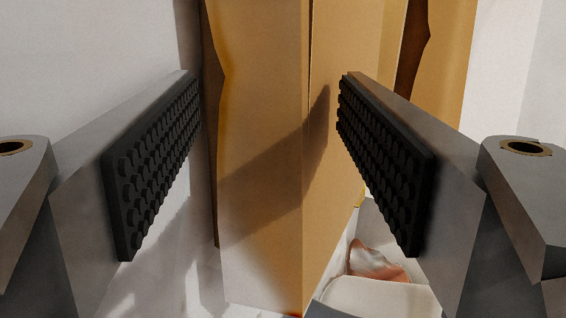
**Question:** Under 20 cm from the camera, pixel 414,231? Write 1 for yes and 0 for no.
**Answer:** 1

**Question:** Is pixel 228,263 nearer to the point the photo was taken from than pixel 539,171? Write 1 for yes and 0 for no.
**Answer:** 0

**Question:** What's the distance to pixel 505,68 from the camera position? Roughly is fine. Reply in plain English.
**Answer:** It's 39 cm away.

